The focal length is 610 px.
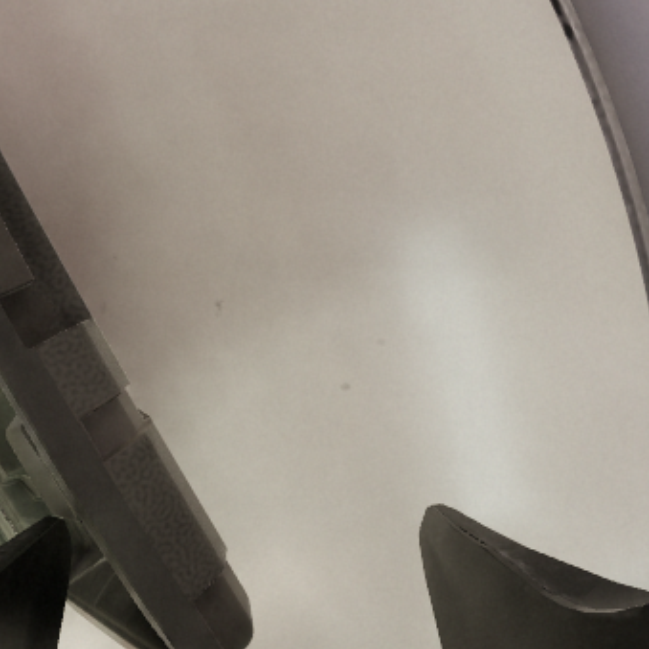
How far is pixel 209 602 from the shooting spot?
0.344 ft

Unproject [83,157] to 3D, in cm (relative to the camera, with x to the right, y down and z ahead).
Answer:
(-9.3, -6.9, 22.6)

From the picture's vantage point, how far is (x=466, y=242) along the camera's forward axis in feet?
0.931

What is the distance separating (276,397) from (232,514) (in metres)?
0.052

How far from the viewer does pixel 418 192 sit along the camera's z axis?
27.6cm

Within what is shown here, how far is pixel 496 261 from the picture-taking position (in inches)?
11.39

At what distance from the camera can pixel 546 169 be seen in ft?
0.996

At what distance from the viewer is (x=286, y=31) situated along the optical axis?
0.258 meters

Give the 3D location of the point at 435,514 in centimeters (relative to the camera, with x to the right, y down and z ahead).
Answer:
(2.7, 4.3, 13.6)

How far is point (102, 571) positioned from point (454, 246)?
0.671 ft

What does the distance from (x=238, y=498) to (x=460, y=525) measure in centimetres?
13.8

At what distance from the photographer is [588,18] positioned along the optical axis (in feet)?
1.174

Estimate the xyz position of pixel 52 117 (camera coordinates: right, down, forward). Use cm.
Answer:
(-10.5, -8.7, 22.2)

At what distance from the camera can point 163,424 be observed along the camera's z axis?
233 mm

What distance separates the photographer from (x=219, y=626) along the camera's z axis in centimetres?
10.5

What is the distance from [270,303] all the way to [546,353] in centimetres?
14.4
